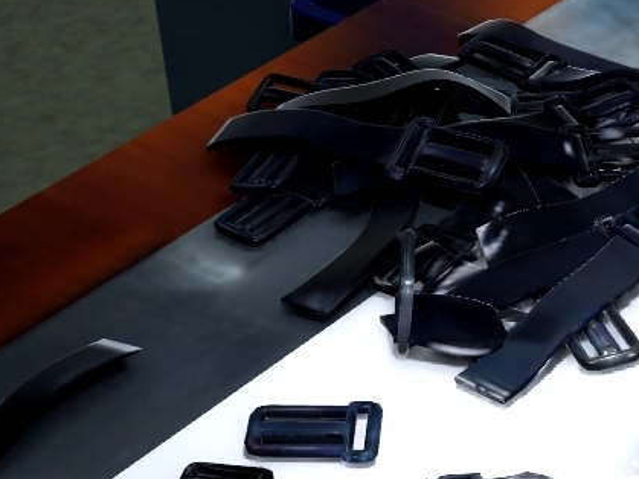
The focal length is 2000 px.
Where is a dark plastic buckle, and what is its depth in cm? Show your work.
Pixel: (328, 429)
Edges: (245, 432), (381, 432)
Size in pixels = 381 − 245 = 136 px
Physical size ≈ 4.4 cm
Distance = focal length × physical size / size in pixels = 2000 × 4.4 / 136 = 64.7 cm
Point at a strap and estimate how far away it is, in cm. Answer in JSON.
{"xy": [557, 72], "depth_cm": 84.4}
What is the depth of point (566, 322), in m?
0.696
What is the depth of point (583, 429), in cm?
66.2
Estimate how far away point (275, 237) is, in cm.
75.4
